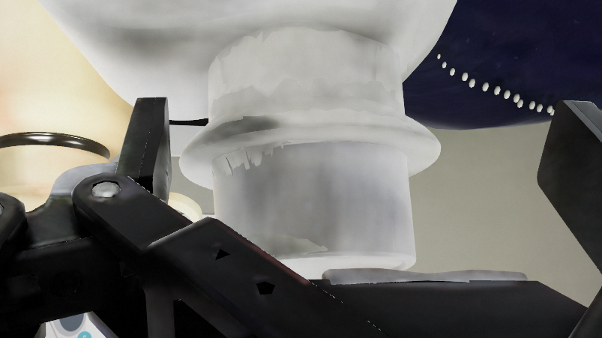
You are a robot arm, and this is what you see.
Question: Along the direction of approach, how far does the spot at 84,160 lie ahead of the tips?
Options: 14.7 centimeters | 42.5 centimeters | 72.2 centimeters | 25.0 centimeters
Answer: 14.7 centimeters

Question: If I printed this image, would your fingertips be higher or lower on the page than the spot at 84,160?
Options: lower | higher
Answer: higher

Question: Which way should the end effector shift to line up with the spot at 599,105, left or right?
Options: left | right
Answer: right

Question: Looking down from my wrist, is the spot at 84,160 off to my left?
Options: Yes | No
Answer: Yes

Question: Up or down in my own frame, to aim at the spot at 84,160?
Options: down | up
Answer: down

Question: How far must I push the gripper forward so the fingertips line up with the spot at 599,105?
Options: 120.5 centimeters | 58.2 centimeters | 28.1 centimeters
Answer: 28.1 centimeters

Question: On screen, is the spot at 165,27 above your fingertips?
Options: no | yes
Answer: yes

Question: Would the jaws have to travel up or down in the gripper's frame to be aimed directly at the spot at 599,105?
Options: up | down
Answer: down

